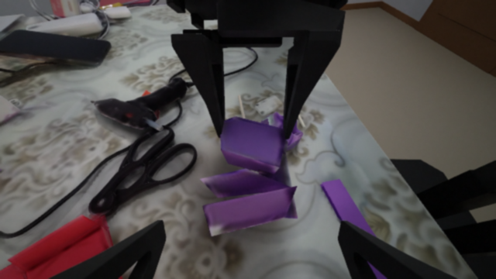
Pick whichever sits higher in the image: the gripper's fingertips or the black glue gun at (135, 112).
the black glue gun at (135, 112)
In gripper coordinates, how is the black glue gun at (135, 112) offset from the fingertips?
16.1 centimeters left / 3.7 centimeters up / 16.9 centimeters forward
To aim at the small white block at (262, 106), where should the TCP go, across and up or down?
1.9 centimeters right / 4.1 centimeters up
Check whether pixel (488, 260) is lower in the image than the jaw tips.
yes
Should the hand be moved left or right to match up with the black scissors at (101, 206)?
left
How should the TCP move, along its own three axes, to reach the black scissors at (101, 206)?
15.6 centimeters left / 4.5 centimeters down / 7.4 centimeters forward
